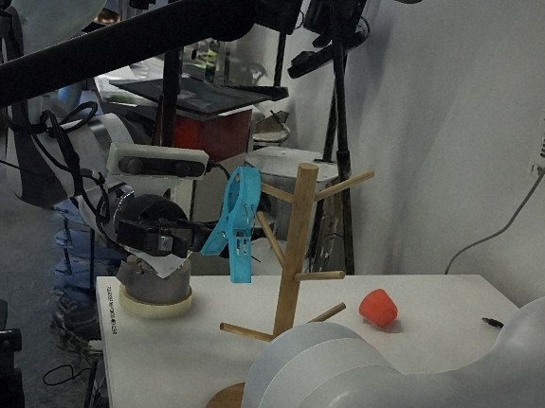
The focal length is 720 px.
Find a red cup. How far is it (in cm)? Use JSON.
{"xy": [377, 309], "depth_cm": 118.1}
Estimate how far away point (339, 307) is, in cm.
89.6
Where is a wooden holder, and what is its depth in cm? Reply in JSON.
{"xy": [306, 190], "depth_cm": 78.9}
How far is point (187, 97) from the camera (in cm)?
183.2
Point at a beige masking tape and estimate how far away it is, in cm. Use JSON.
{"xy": [137, 308], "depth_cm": 111.9}
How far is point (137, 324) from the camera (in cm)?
110.5
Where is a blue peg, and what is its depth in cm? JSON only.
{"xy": [242, 218], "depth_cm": 75.6}
